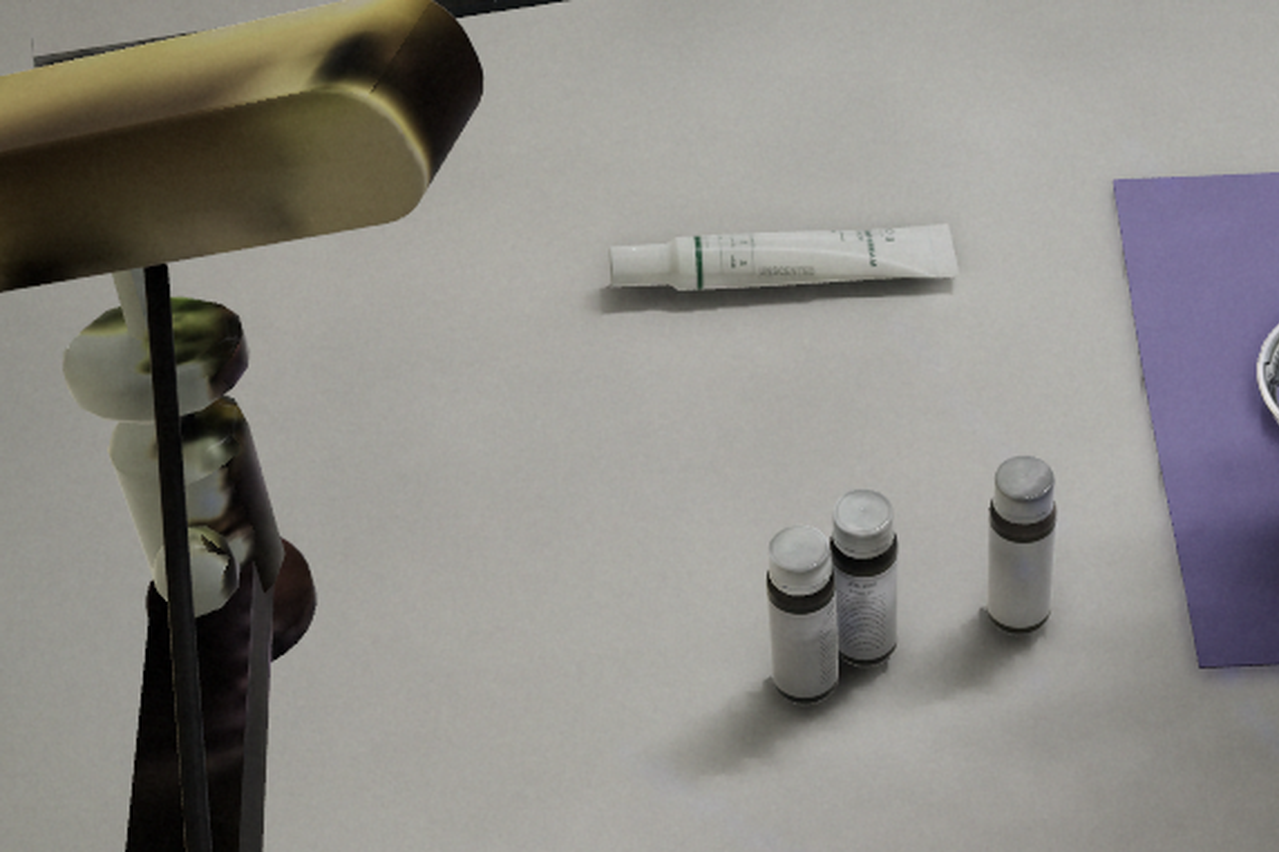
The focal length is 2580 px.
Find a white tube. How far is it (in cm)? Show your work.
Pixel: (759, 260)
Edge pixels: (695, 262), (954, 250)
Span in pixels = √((954 − 695)² + (262 − 250)²) = 259 px
Real span ≈ 10.9 cm
Distance from the camera = focal length × real span / span in pixels = 2580 × 10.9 / 259 = 108.6 cm
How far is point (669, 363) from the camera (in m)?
1.045
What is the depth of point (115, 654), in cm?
95.5
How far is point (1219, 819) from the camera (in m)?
0.901
